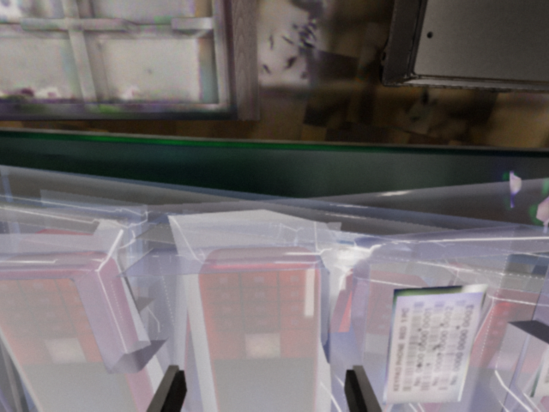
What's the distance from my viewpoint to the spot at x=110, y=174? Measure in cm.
about 15.5 cm
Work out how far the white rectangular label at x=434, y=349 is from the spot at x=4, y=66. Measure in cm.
about 48.7 cm
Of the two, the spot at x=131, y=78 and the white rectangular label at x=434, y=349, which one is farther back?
the spot at x=131, y=78
